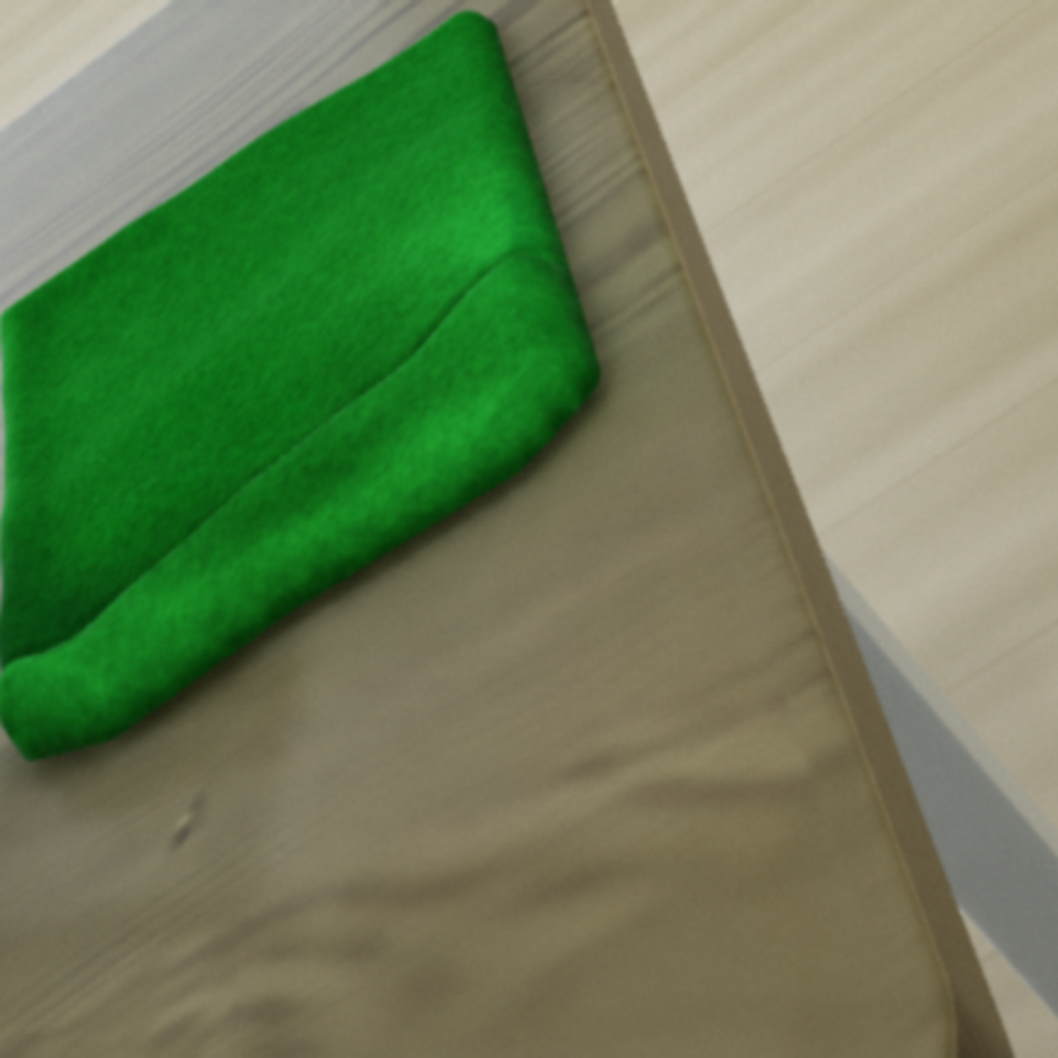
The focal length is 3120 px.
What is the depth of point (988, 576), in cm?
175.5
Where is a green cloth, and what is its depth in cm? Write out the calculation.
Pixel: (295, 285)
Opposite edges: (0, 560), (548, 199)
Size in pixels = sqrt((548 - 0)^2 + (560 - 199)^2) = 656 px
Real size: about 16.2 cm
Depth = focal length * real size / size in pixels = 3120 * 16.2 / 656 = 77.0 cm
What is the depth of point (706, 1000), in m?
0.530
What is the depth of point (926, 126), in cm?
210.1
